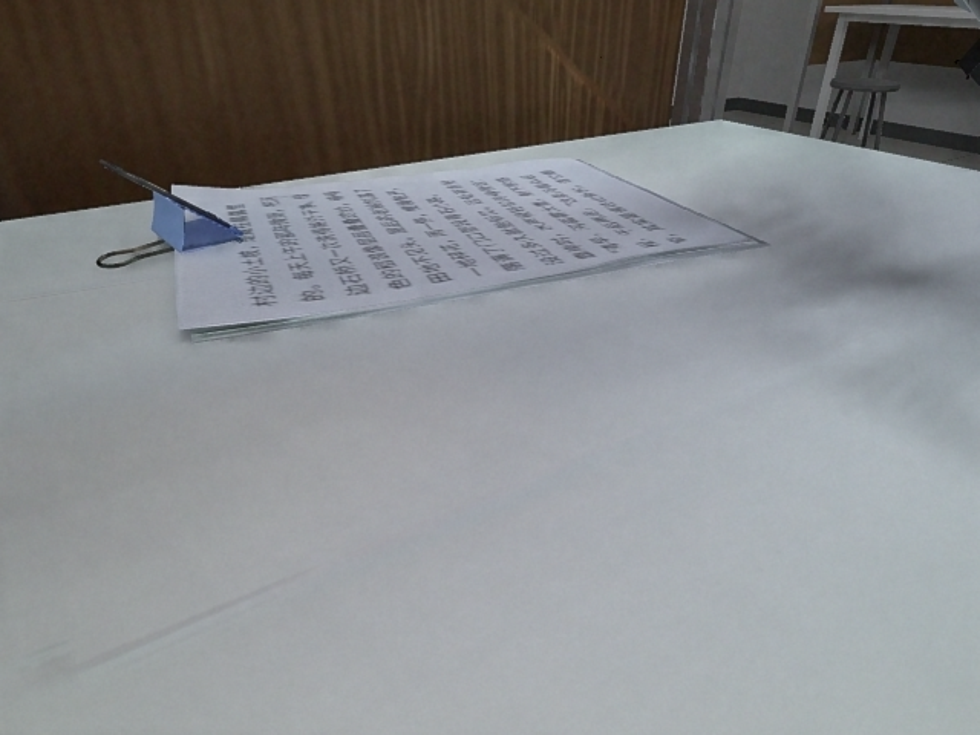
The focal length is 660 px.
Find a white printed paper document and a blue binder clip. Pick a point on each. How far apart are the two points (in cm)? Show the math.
White printed paper document: at (262, 288), depth ≈ 30.3 cm
Blue binder clip: at (173, 216), depth ≈ 34.3 cm
Gap across the image ≈ 7.3 cm
Depth gap = 34.3 − 30.3 = 4.0 cm
Total distance = √(gap across the image² + depth gap²) = √(7.3² + 4.0²) = 8.3 cm
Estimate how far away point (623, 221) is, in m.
0.399
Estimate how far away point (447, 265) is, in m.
0.335
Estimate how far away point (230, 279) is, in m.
0.310
